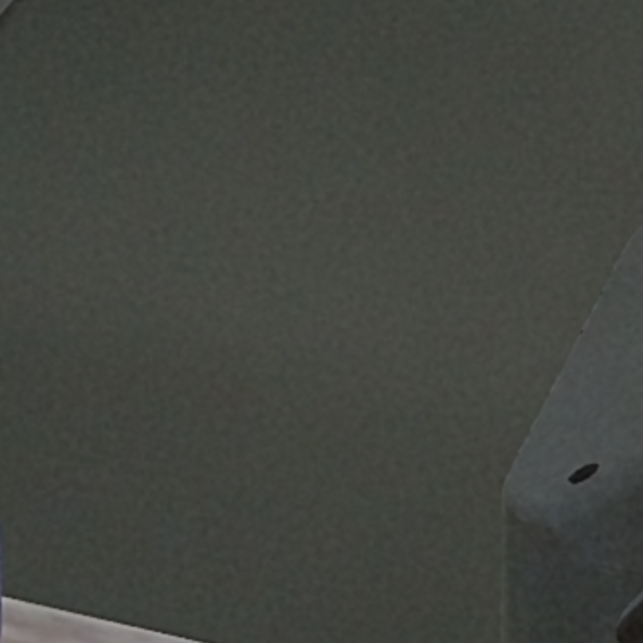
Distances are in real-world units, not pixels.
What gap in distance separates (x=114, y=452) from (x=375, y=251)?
193 millimetres

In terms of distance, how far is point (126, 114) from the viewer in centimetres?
241.1

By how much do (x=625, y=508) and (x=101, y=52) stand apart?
3.109ft

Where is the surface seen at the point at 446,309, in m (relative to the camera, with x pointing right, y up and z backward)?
(0.057, 0.005, -2.271)

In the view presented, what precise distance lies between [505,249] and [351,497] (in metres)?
0.203

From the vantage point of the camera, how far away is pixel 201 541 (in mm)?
2132

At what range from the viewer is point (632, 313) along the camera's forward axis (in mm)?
1651

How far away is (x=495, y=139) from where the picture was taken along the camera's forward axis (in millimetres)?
2387

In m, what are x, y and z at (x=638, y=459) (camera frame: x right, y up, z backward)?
(0.099, -0.043, -1.552)

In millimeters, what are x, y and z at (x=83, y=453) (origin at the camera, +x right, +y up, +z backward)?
(-104, -58, -2186)

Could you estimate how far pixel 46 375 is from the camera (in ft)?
7.332

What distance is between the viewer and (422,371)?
7.322ft

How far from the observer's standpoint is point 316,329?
2260 millimetres

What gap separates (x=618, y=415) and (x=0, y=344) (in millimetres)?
710

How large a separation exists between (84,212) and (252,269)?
0.093 meters

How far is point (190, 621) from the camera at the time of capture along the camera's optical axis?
6.847 ft

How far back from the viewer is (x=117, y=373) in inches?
87.99
